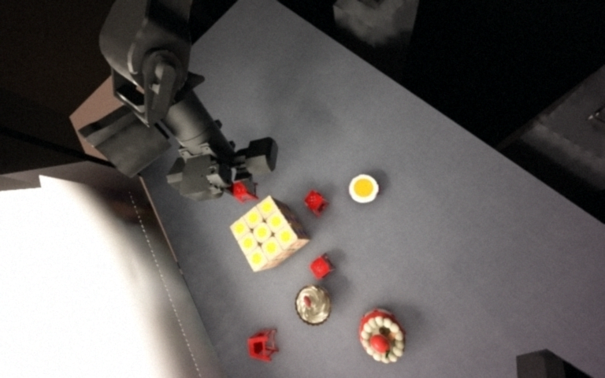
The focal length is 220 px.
Q: Is it the case that the red toy stool at 243,192 is closer to the camera than the surface at 525,82? Return a boolean.
A: True
Q: Is it the case that the surface at 372,44 is closer to the camera than the puzzle cube at 265,235? Return a boolean.
A: False
Q: Is it the case that the toy cupcake at 316,310 is closer to the camera than the surface at 541,143? Return a boolean.
A: True
